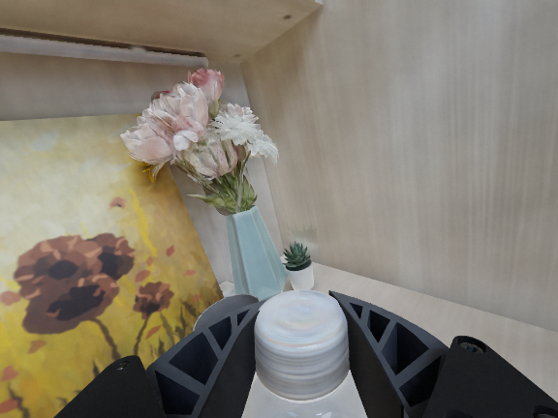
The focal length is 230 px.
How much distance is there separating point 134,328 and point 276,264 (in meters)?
0.237

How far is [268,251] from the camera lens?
0.436 m

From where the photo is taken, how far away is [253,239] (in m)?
0.417

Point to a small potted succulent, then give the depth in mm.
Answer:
[298, 266], 473 mm

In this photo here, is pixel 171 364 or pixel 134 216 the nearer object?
pixel 171 364

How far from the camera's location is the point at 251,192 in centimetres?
41.8

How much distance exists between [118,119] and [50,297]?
0.846 ft

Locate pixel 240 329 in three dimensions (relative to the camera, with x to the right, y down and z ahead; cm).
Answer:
(-1.3, 4.2, 8.2)

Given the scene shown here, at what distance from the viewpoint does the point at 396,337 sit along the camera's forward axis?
0.077 meters

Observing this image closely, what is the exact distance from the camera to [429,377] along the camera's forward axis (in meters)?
0.058

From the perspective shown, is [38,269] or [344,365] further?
[38,269]

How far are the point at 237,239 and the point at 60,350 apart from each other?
254 millimetres

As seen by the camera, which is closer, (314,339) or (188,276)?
(314,339)

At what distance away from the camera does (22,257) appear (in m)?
0.303

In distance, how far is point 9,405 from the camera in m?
0.283

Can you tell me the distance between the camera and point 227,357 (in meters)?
0.068

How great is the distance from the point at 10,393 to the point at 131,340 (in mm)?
111

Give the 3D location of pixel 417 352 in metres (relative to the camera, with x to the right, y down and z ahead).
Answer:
(0.043, 0.045, 0.068)
